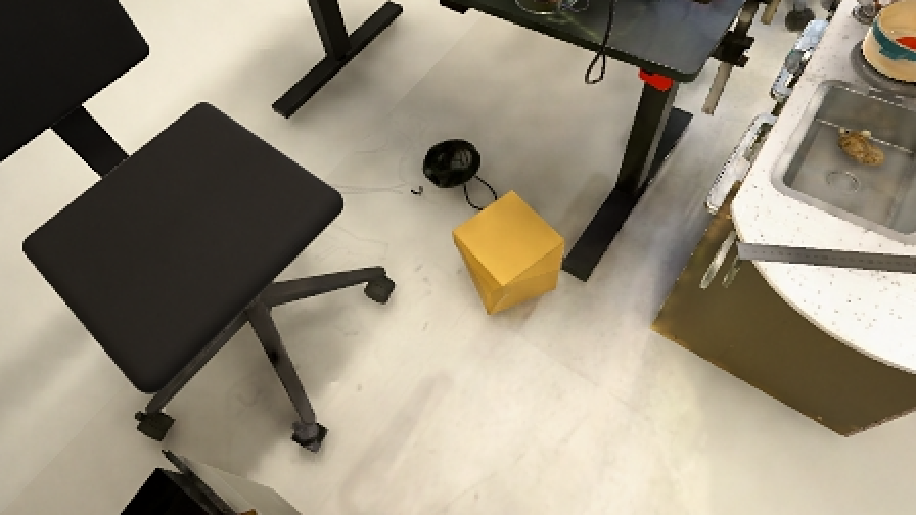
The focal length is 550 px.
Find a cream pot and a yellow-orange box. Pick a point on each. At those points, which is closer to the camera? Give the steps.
Cream pot: pixel (914, 17), depth ≈ 83.0 cm
Yellow-orange box: pixel (508, 236), depth ≈ 121.3 cm
Compare the depths: 83.0 < 121.3
Closer to the camera: cream pot
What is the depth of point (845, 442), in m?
1.06
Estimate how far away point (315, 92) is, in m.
1.81
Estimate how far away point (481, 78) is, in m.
1.75
